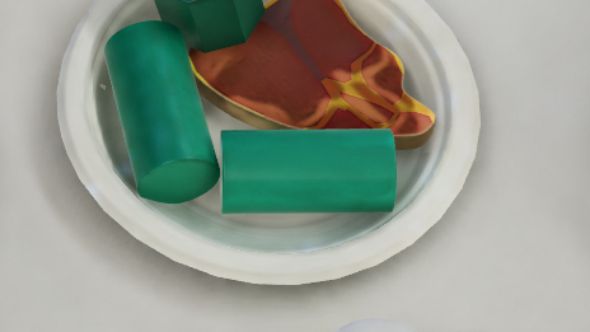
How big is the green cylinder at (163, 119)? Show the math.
True size ≈ 6.6 cm
Edge pixels: (139, 21), (184, 202)
Size in pixels = √((184 - 139)² + (202 - 21)²) = 187 px
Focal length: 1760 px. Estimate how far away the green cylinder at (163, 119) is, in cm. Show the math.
Depth = focal length × true size / size in pixels = 1760 × 6.6 / 187 = 62.1 cm
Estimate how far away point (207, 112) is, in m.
0.644
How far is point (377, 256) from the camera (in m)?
0.598
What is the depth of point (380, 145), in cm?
60.5
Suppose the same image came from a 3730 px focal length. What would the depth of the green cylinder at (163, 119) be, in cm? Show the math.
Depth = focal length × true size / size in pixels = 3730 × 6.6 / 187 = 131.6 cm
